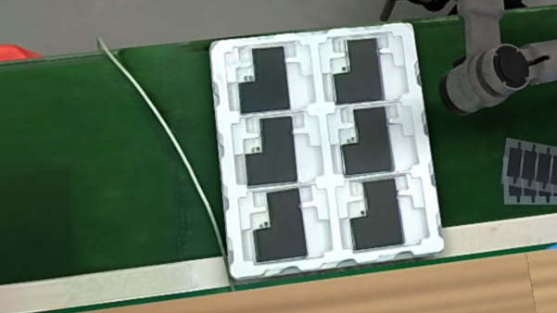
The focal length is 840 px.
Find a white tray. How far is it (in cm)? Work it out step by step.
Position in the image: (339, 192)
Opposite edges: (308, 32), (337, 267)
Size in the image = √((337 − 308)² + (267 − 32)²) = 237 px
Actual size ≈ 32.0 cm
Distance from the camera = focal length × actual size ÷ size in the image = 840 × 32.0 ÷ 237 = 113.4 cm
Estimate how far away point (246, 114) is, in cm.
113.9
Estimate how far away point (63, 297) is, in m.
1.093
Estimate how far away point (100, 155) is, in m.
1.136
